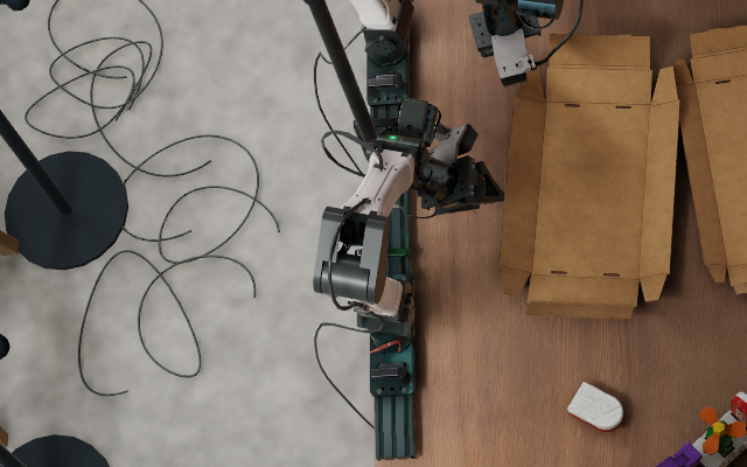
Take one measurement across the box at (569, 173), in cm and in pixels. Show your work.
Physical size ≈ 26.8 cm
Endpoints: (507, 170), (675, 180)
Apparent size = √((675 − 507)² + (180 − 170)²) = 168 px
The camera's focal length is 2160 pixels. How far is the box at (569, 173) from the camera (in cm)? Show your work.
Depth = focal length × physical size ÷ apparent size = 2160 × 26.8 ÷ 168 = 344.6 cm
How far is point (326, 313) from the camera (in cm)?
425.7
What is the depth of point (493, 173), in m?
3.504
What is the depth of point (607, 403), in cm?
330.3
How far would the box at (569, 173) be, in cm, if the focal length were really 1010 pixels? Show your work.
Depth = focal length × physical size ÷ apparent size = 1010 × 26.8 ÷ 168 = 161.1 cm
